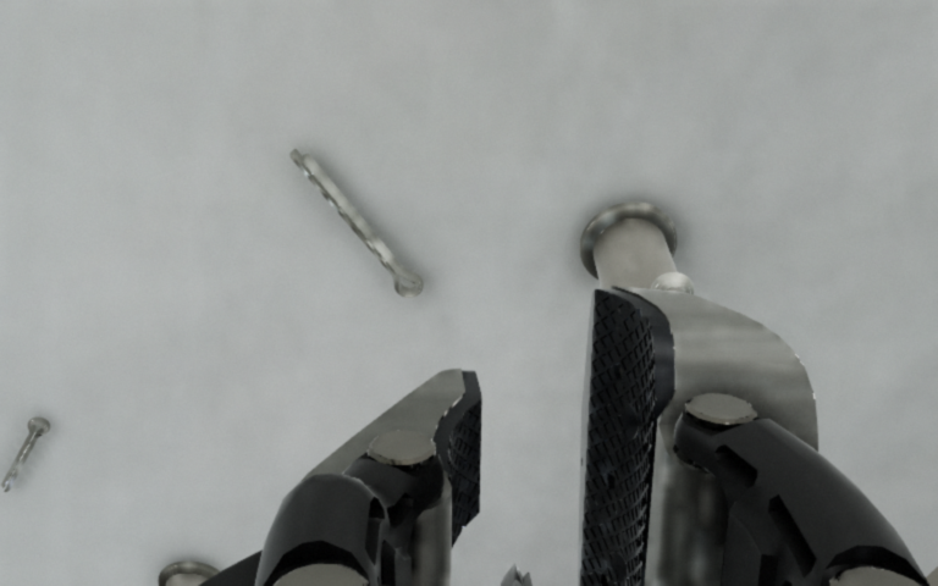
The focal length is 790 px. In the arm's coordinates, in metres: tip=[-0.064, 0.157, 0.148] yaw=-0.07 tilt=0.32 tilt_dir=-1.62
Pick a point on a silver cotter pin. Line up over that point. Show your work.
Silver cotter pin: at (32, 420)
Where the gripper would land: (506, 187)
Offset right in the image: about -0.151 m
Offset up in the image: about -0.085 m
Image right, in the arm's axes = (cos(yaw), sin(yaw)) = (cos(-0.07), sin(-0.07)) = (0.998, -0.070)
Image up, in the arm's axes = (-sin(yaw), cos(yaw)) = (0.070, 0.998)
Move = offset right * image right + offset up * image up = -0.151 * (0.998, -0.070) + (-0.085) * (0.070, 0.998) = (-0.157, -0.074) m
New position = tip + move = (-0.064, 0.157) + (-0.157, -0.074) = (-0.221, 0.083) m
Distance to move = sqrt((-0.157)^2 + (-0.074)^2) = 0.174 m
Lined up to begin with (within 0.02 m)? 0.174 >= 0.02, so no
